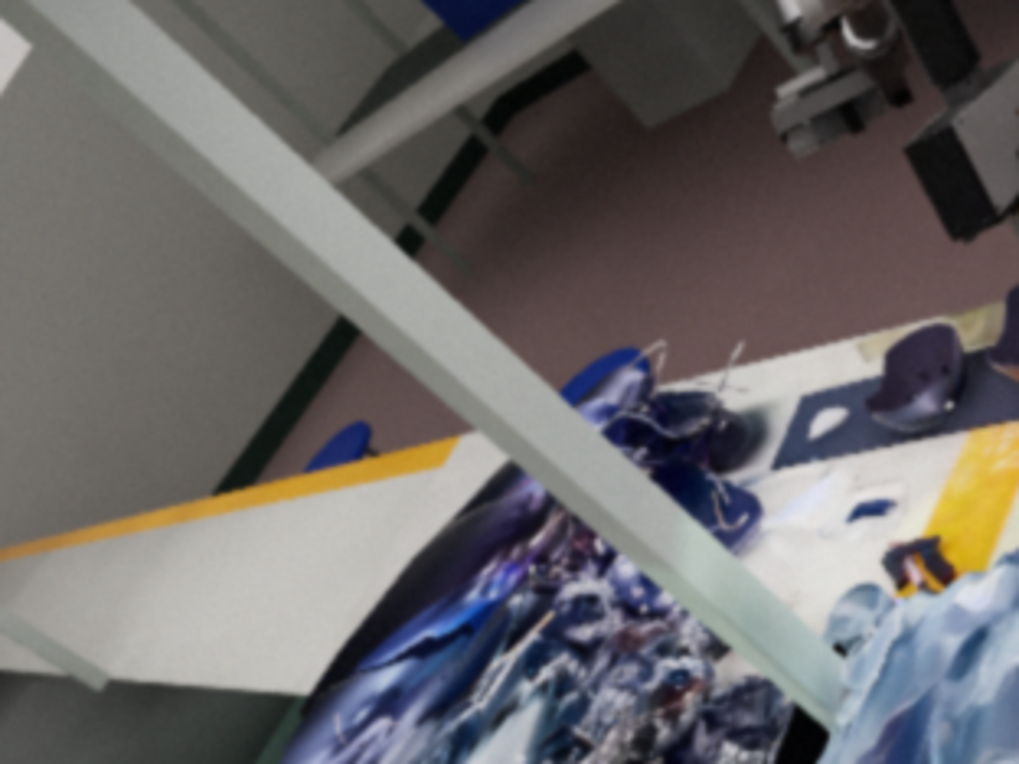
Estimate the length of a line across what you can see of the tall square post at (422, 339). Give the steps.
Actual size ≈ 4.6 cm
Endpoints: (402, 364), (456, 300)
Apparent size = √((456 − 402)² + (364 − 300)²) = 84 px
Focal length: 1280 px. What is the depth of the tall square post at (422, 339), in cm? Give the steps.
Depth = focal length × actual size / apparent size = 1280 × 4.6 / 84 = 70.1 cm
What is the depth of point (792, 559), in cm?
115.5
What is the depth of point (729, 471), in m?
1.33
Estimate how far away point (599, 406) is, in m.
1.29
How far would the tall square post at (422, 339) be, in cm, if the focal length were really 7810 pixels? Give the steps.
Depth = focal length × actual size / apparent size = 7810 × 4.6 / 84 = 427.7 cm
